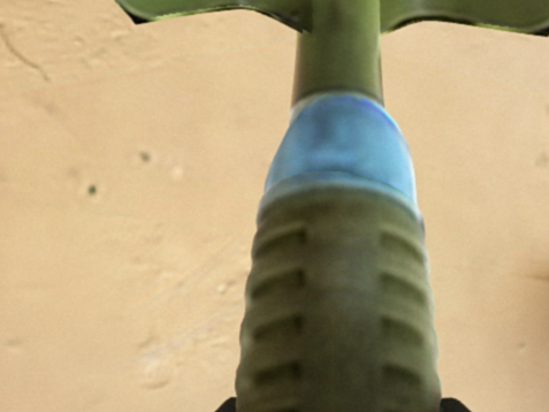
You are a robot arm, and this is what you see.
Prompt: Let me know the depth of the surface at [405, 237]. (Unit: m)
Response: 0.116 m

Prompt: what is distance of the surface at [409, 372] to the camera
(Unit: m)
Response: 0.101 m

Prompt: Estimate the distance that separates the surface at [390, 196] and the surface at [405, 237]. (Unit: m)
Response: 0.007 m

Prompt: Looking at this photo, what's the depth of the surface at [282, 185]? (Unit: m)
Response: 0.121 m

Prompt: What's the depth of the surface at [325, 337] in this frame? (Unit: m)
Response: 0.101 m

